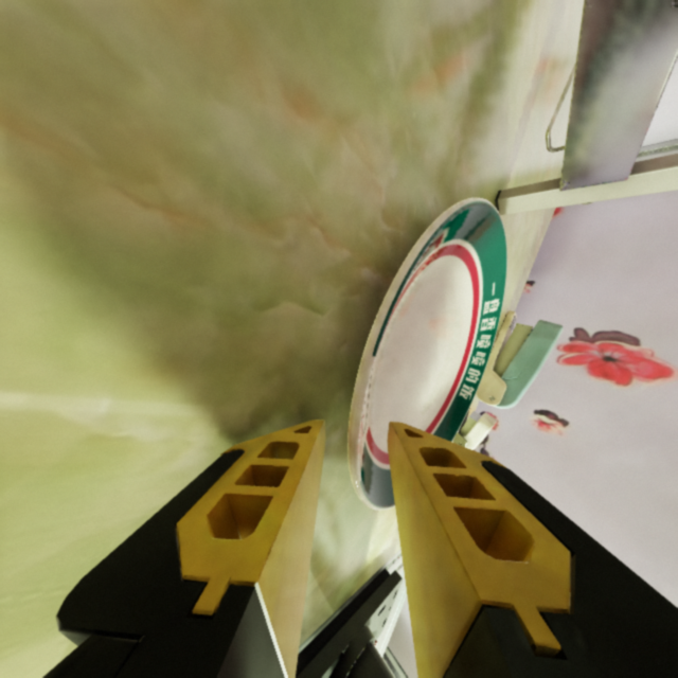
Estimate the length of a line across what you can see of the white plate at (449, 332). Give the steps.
True size ≈ 17.1 cm
Edge pixels: (369, 507), (484, 199)
Size in the image = √((484 - 369)² + (507 - 199)²) = 329 px
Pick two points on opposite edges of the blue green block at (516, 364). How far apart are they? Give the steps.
True size ≈ 13.4 cm
Edge pixels: (500, 408), (532, 326)
Size in the image = √((532 - 500)² + (408 - 326)²) = 88 px
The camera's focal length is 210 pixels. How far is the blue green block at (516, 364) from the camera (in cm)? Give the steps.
Depth = focal length × true size / size in the image = 210 × 13.4 / 88 = 32.0 cm
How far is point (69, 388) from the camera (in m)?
0.046
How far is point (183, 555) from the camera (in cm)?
3.4
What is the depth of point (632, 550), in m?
0.286
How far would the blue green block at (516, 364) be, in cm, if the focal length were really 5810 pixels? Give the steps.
Depth = focal length × true size / size in the image = 5810 × 13.4 / 88 = 884.7 cm
